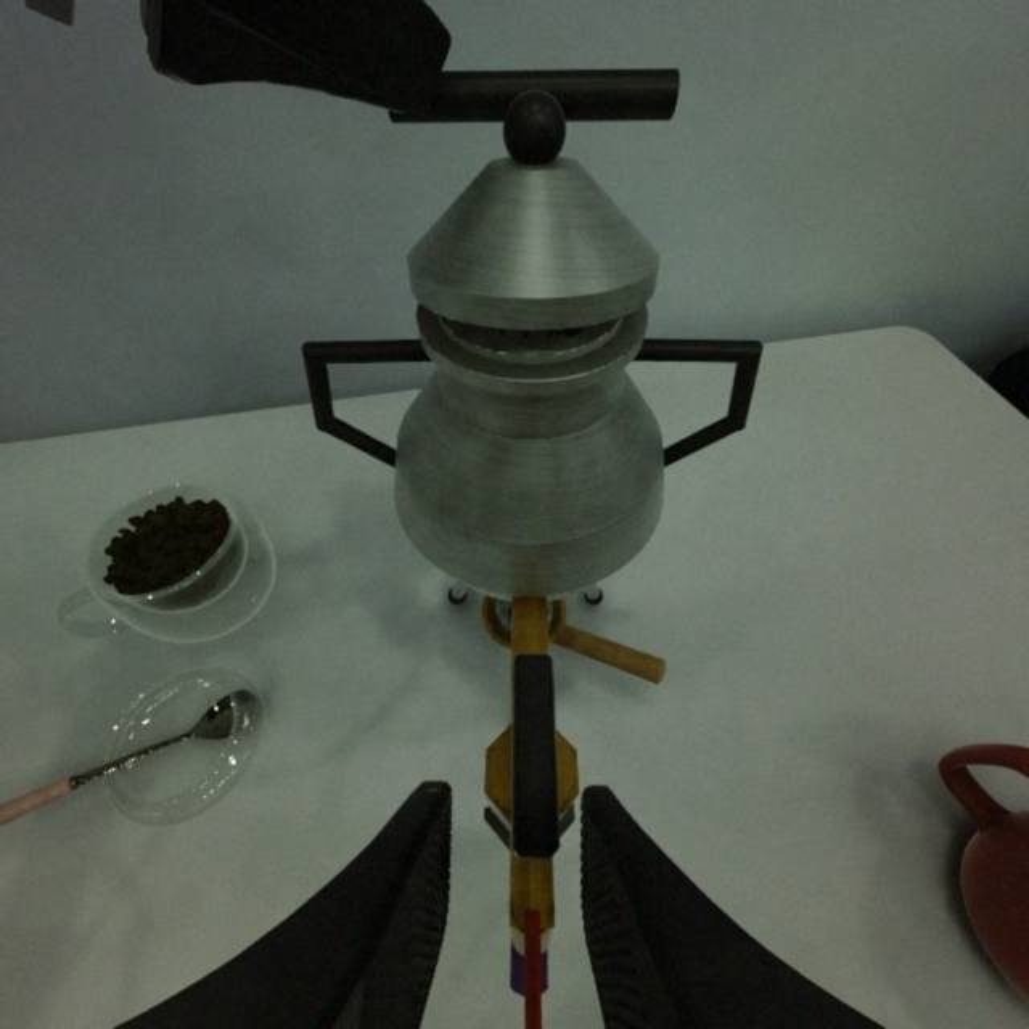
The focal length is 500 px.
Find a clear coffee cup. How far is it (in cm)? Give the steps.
Location: (245, 571)
Edges: (163, 639), (172, 482)
Size in pixels = sqrt((172 - 163)^2 + (639 - 482)^2) = 157 px
Physical size: about 10.1 cm
Distance = focal length * physical size / size in pixels = 500 * 10.1 / 157 = 32.2 cm
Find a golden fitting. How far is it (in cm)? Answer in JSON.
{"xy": [521, 772], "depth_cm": 10.6}
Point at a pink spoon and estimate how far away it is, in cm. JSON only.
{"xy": [31, 801], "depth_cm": 25.6}
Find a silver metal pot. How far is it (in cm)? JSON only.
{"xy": [479, 460], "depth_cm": 15.3}
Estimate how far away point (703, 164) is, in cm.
40.1
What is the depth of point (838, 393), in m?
0.496
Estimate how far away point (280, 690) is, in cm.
32.9
